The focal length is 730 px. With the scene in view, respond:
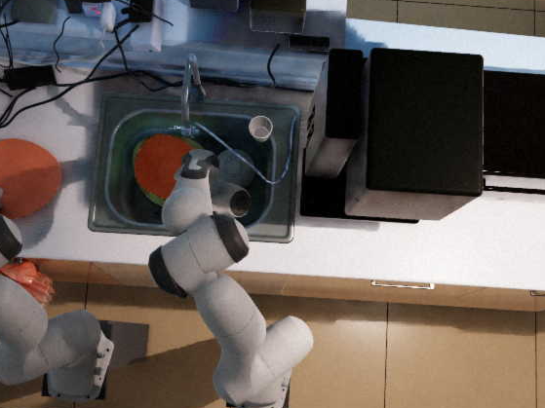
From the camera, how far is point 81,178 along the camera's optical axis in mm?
2115

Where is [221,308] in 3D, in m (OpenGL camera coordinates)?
(-0.103, -0.211, -1.489)

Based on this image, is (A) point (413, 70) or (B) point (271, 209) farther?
(B) point (271, 209)

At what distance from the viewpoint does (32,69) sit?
2.136 metres

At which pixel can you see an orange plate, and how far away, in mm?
(36, 177), 2095 mm

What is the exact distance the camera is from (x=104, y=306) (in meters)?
2.911

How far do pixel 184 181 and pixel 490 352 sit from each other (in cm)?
175.1

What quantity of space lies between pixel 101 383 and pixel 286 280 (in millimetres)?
697

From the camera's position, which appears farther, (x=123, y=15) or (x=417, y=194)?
(x=123, y=15)

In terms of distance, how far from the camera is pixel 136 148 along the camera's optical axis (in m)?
2.285

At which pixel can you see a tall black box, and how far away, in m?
(383, 108), 1.541 m

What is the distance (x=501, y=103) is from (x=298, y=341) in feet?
2.639

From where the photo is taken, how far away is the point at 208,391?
9.403 ft

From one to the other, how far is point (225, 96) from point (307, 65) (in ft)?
0.892

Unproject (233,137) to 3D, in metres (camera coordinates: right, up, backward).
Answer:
(-0.123, 0.209, -2.317)

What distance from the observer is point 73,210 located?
209.8 centimetres

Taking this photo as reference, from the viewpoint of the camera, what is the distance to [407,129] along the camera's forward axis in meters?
1.535

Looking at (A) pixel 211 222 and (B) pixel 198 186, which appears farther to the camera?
(B) pixel 198 186

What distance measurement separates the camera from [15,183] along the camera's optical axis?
209.1 cm
